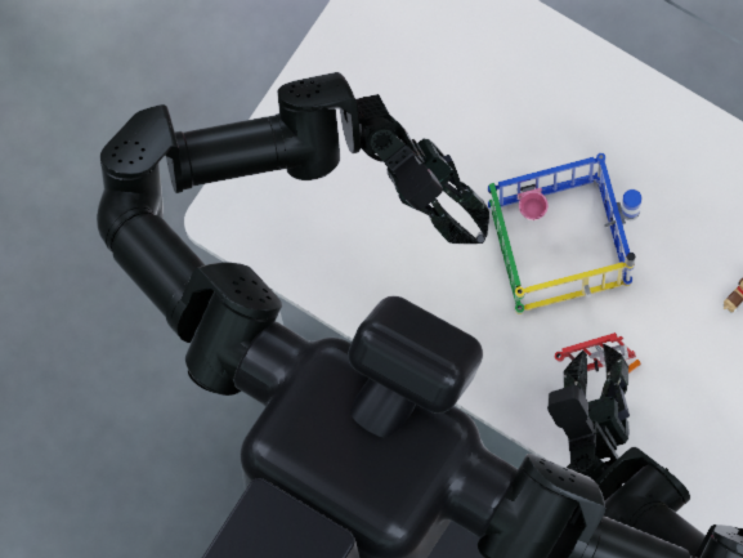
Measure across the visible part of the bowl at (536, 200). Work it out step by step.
Actual size ≈ 5.6 cm
Edge pixels: (524, 186), (540, 218)
Apparent size = √((540 - 524)² + (218 - 186)²) = 36 px
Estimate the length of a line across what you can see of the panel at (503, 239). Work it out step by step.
Actual size ≈ 20.0 cm
Edge pixels: (490, 183), (522, 312)
Apparent size = √((522 - 490)² + (312 - 183)²) = 133 px
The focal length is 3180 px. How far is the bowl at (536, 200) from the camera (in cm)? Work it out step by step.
Depth = focal length × actual size / apparent size = 3180 × 5.6 / 36 = 494.7 cm
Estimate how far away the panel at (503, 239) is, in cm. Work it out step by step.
Depth = focal length × actual size / apparent size = 3180 × 20.0 / 133 = 478.2 cm
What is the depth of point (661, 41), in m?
5.68
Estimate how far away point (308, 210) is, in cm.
478.2
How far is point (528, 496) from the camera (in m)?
3.96
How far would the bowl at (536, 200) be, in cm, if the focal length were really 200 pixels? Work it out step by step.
Depth = focal length × actual size / apparent size = 200 × 5.6 / 36 = 31.1 cm
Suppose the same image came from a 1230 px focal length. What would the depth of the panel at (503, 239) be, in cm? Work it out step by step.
Depth = focal length × actual size / apparent size = 1230 × 20.0 / 133 = 185.0 cm
